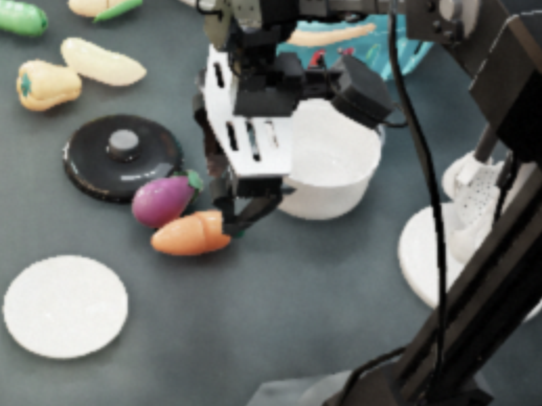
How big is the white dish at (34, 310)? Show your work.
Physical size ≈ 9.8 cm
Opposite edges: (4, 306), (127, 306)
Size in pixels = 127 - 4 = 123 px
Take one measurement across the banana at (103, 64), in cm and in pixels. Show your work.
Physical size ≈ 8.9 cm
Opposite edges: (60, 49), (139, 78)
Size in pixels = sqrt((139 - 60)^2 + (78 - 49)^2) = 84 px
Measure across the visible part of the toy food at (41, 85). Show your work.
Physical size ≈ 6.3 cm
Opposite edges: (16, 85), (81, 85)
Size in pixels = 81 - 16 = 65 px
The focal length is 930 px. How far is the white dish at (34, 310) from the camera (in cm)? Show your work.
Distance = focal length * physical size / size in pixels = 930 * 9.8 / 123 = 74.1 cm
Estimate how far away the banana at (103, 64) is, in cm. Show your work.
Distance = focal length * physical size / size in pixels = 930 * 8.9 / 84 = 98.5 cm
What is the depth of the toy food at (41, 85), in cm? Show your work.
Distance = focal length * physical size / size in pixels = 930 * 6.3 / 65 = 90.1 cm
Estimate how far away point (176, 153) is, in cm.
88.4
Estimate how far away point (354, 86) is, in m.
0.69
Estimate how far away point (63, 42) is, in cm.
96.8
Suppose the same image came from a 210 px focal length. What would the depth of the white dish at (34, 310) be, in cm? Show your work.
Distance = focal length * physical size / size in pixels = 210 * 9.8 / 123 = 16.7 cm
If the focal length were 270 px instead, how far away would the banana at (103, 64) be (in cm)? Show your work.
Distance = focal length * physical size / size in pixels = 270 * 8.9 / 84 = 28.6 cm
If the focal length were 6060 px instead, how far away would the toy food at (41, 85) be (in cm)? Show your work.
Distance = focal length * physical size / size in pixels = 6060 * 6.3 / 65 = 587.4 cm
